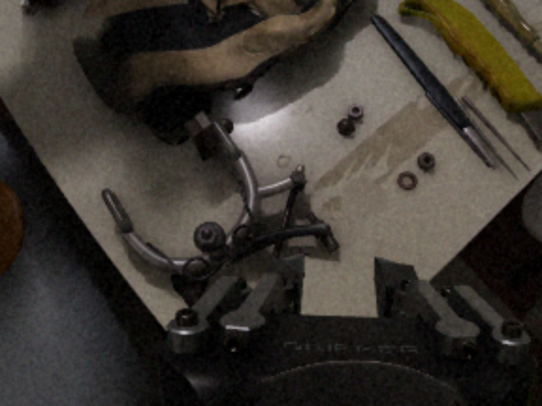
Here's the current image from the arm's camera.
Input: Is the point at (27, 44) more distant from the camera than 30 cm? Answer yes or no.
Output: yes
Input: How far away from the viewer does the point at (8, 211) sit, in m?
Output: 0.39
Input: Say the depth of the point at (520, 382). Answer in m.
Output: 0.10
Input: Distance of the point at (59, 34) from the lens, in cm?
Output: 39
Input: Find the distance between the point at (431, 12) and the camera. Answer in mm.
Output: 358
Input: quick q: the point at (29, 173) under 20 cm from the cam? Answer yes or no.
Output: no
